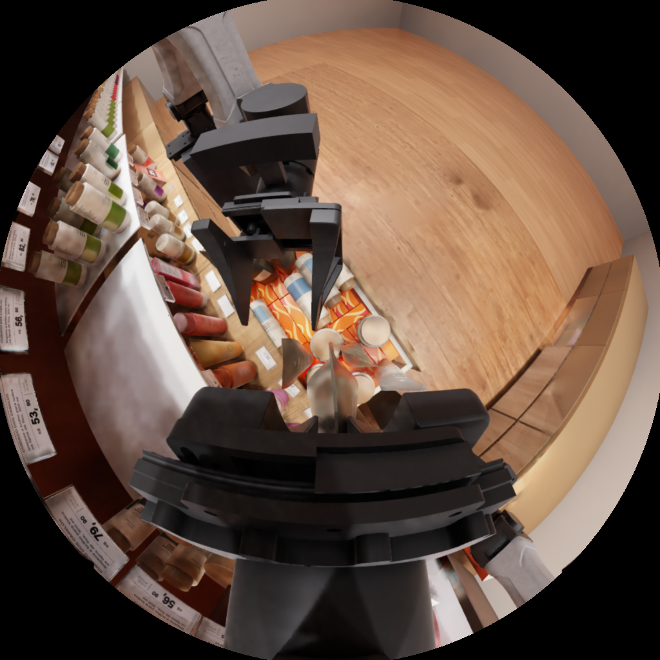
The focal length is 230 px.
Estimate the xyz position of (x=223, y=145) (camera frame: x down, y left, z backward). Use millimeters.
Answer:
(-122, 71, -108)

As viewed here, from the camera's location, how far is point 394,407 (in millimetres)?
814

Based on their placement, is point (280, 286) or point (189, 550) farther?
point (280, 286)

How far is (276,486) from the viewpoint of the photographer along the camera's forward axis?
35 millimetres

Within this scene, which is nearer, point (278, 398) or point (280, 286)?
point (278, 398)

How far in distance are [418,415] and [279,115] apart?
208mm

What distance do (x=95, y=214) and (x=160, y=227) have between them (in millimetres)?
281

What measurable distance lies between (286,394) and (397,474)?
1.898 ft

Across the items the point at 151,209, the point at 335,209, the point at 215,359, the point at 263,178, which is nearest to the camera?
the point at 335,209

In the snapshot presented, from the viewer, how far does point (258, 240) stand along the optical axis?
0.671 feet

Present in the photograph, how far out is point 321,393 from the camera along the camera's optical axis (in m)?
0.15

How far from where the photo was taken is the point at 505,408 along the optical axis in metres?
0.96

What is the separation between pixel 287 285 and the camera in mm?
612

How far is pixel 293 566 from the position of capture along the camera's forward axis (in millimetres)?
30

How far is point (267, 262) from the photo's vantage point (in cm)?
57.0

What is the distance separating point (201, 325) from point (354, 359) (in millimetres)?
343

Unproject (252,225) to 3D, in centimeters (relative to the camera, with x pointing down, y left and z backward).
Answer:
(-9.8, 7.3, -19.3)
